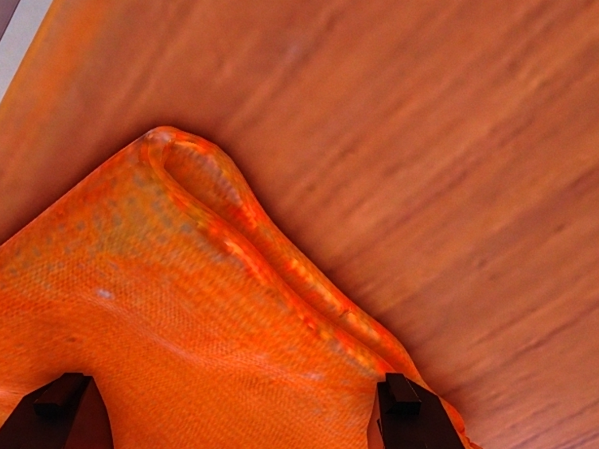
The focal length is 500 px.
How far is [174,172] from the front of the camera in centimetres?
7.2

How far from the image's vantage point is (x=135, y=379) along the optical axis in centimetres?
9.7

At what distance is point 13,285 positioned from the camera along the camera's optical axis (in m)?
0.08

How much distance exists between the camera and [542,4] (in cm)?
6.4

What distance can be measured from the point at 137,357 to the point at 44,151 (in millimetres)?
41

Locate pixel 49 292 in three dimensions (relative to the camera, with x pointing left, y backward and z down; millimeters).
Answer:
(40, -80, 11)

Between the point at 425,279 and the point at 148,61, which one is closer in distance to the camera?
the point at 148,61

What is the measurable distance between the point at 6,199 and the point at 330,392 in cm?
6.5

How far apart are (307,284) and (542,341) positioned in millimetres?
53

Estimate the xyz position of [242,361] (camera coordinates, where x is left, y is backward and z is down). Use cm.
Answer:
(1.0, -8.9, 2.4)

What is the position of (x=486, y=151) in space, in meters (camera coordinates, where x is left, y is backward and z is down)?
(-0.029, -0.077, -0.011)

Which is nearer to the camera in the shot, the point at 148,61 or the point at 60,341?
the point at 148,61

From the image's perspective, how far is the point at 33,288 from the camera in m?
0.08

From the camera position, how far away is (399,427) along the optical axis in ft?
0.28

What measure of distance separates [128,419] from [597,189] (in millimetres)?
98

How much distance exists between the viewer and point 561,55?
0.07 metres

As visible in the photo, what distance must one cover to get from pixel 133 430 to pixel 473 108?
9.0 cm

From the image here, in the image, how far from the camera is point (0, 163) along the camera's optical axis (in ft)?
0.25

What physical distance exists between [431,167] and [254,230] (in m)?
0.03

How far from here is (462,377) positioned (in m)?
0.11
